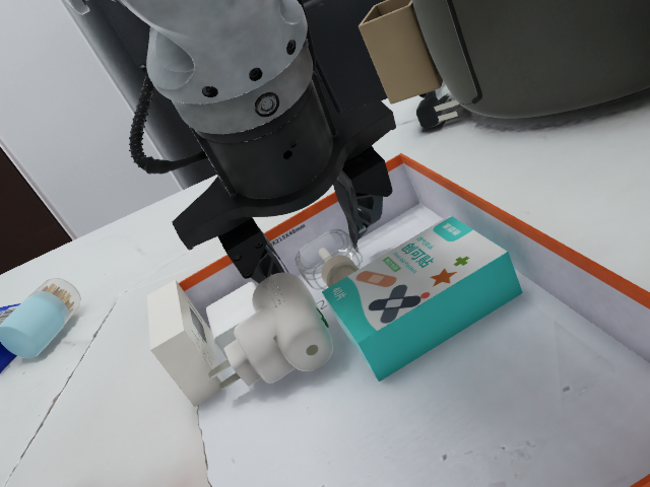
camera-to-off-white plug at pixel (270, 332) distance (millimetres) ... 356
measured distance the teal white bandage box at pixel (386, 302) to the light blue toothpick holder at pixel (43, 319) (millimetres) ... 377
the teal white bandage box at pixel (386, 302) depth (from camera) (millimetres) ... 342
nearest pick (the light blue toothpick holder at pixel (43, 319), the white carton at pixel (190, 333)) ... white carton
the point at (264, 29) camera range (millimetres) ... 255
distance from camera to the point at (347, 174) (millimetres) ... 374
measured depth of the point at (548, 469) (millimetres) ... 251
